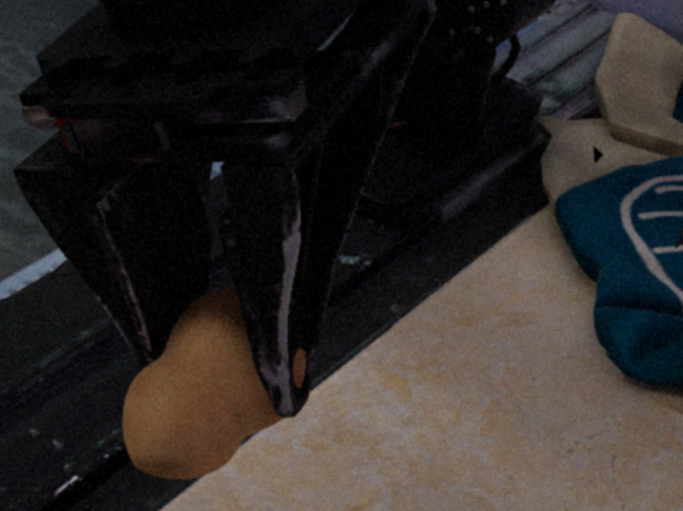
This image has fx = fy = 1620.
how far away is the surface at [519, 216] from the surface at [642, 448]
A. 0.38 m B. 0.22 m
B. 0.22 m
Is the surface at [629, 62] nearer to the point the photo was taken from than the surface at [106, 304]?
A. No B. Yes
A. No
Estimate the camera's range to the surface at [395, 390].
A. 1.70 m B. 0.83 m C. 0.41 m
B. 0.83 m
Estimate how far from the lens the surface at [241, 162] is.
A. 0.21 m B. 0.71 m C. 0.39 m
C. 0.39 m
